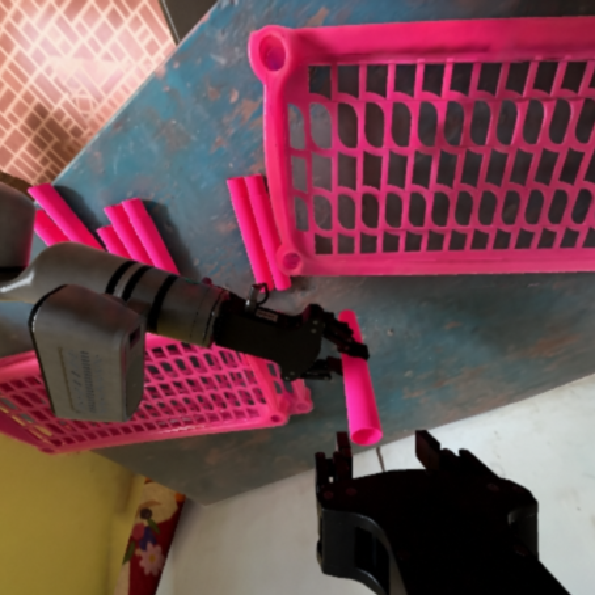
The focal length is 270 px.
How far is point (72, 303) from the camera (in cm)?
13.3
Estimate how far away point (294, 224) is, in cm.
33.7
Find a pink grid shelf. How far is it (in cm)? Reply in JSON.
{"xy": [537, 38], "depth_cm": 26.5}
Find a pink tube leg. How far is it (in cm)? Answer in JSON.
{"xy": [355, 375], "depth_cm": 25.2}
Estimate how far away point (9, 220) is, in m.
0.20
